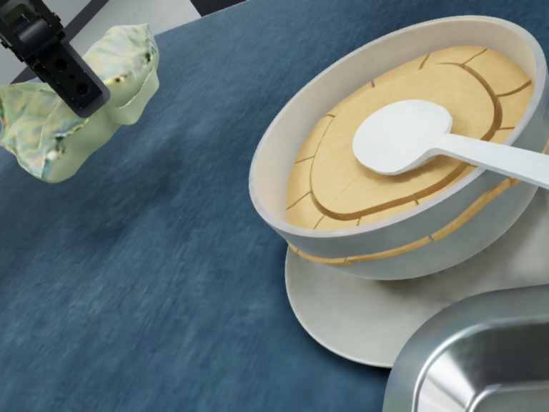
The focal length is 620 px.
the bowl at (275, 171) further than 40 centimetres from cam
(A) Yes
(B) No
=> (B)
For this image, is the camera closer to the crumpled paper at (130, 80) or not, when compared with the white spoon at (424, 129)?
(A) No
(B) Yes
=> (A)
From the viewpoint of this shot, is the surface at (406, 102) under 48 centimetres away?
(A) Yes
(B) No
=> (A)
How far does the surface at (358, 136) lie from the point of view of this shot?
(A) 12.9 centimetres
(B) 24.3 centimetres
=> (B)
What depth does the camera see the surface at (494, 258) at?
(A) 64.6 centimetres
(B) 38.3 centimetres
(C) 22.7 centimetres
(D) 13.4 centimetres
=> (C)
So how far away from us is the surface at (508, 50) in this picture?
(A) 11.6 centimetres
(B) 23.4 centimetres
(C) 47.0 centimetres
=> (B)
